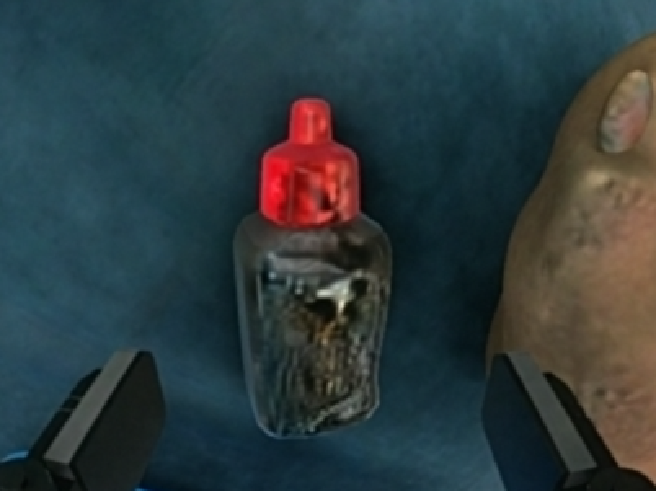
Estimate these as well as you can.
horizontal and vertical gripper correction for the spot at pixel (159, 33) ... Left 5.0 centimetres, up 7.9 centimetres.
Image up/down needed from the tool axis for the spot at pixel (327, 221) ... Up.
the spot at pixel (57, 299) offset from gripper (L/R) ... Left 9.1 centimetres.
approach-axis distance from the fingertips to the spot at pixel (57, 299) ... 3.9 centimetres.
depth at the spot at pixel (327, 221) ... 12.8 centimetres.
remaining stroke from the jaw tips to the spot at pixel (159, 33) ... 5.3 centimetres.
